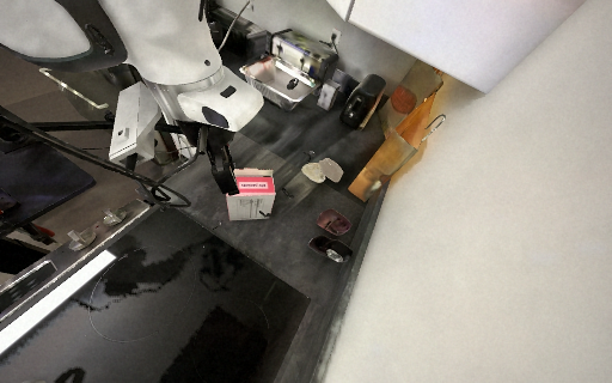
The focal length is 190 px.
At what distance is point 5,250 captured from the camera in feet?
1.884

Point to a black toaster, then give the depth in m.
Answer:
(373, 91), 0.916 m

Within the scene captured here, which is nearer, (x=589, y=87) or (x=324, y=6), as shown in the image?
(x=589, y=87)

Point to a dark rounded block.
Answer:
[319, 244]

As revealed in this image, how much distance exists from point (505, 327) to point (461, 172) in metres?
0.258

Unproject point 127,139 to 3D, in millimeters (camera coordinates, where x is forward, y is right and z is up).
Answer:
(216, -200, 58)

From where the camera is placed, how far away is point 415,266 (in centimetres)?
31.9

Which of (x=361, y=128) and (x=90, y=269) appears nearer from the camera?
(x=90, y=269)

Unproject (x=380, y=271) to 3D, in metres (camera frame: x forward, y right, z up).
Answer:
(0.418, 0.161, -0.172)

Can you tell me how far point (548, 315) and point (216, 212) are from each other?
653mm

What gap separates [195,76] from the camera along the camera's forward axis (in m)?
0.204

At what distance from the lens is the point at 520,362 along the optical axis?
14.4 cm

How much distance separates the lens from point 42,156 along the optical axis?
59.9 centimetres

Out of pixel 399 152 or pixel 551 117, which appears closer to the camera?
pixel 551 117

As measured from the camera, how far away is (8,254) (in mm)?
586

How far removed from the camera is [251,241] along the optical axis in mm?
585

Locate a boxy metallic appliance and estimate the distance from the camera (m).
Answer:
(298, 55), 0.999 m

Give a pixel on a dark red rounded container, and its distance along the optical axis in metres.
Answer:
(331, 218), 0.612 metres

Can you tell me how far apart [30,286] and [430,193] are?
90.4 centimetres

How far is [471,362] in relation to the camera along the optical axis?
172 millimetres

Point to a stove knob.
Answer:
(85,239)

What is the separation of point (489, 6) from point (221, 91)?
49.1cm
